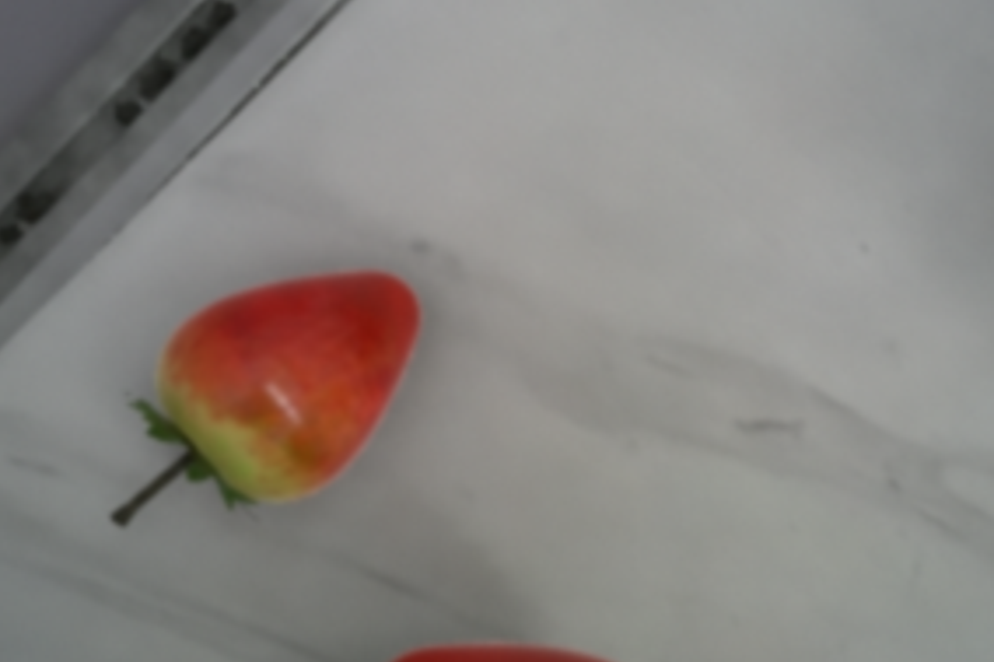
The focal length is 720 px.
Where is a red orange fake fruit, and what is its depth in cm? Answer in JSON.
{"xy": [323, 338], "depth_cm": 17.0}
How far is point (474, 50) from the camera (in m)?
0.209
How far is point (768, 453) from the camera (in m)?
0.221
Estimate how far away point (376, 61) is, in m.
0.210
